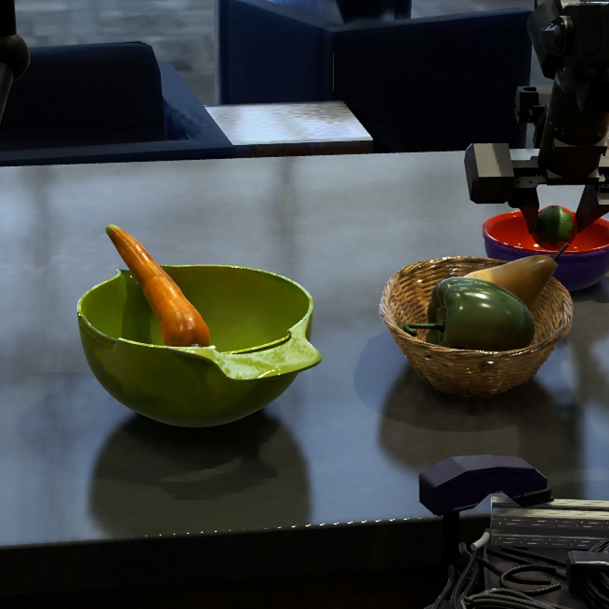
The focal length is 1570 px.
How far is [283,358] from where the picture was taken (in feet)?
3.777

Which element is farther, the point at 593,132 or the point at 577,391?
the point at 593,132

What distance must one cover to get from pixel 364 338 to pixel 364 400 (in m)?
0.135

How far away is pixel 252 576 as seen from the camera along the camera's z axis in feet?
3.588

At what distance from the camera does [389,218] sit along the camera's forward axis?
5.727 ft

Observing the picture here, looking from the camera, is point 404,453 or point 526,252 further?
point 526,252

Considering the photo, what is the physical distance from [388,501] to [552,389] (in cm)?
24.8

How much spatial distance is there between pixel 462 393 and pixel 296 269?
1.165 feet

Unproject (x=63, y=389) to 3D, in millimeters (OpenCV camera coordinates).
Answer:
(-201, 71, 1306)

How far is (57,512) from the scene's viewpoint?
1.104 m

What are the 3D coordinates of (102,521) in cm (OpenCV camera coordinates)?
(-14.1, 15.1, 109.3)

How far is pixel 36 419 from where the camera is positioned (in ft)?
4.100

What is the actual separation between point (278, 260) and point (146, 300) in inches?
12.48

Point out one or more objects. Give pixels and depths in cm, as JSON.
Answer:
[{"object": "orange carrot", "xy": [163, 302], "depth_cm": 128.1}]

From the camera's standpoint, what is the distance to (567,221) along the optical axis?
1536 millimetres

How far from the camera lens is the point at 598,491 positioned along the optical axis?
113.6 centimetres

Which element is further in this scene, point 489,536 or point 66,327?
point 66,327

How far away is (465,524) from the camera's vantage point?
3.618 feet
